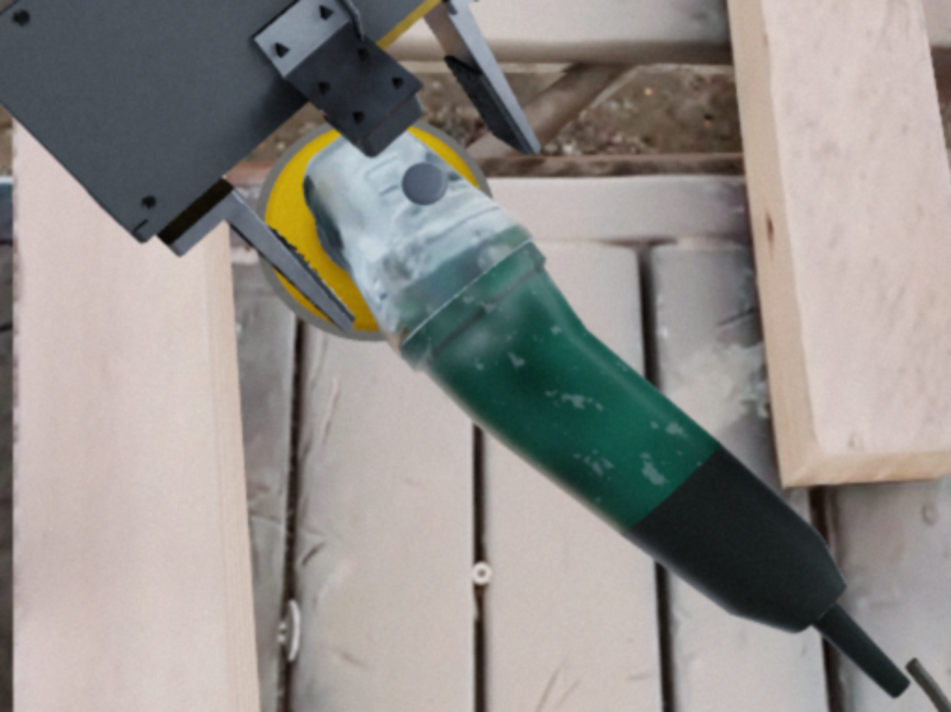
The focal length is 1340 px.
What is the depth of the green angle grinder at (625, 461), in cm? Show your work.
Actual size ≈ 26.9 cm
Edges: (325, 147), (789, 633)
Size in the image = √((789 - 325)² + (633 - 147)²) = 672 px
Depth = focal length × actual size / size in the image = 1340 × 26.9 / 672 = 53.6 cm
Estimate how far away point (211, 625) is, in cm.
46.5
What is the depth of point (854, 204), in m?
0.565
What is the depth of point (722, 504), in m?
0.534
